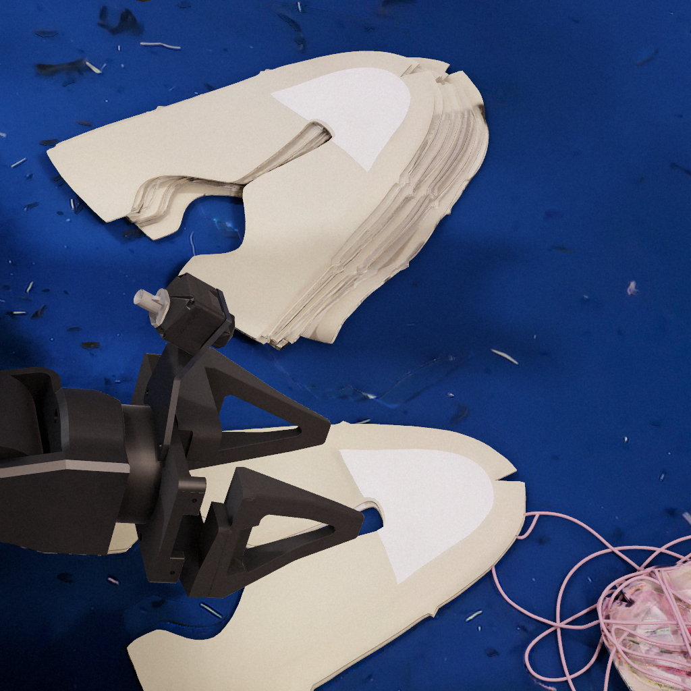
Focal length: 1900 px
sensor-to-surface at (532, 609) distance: 1.3 m
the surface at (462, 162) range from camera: 1.5 m
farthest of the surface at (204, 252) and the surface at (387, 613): the surface at (204, 252)
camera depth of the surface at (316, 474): 1.3 m
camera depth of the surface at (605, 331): 1.4 m
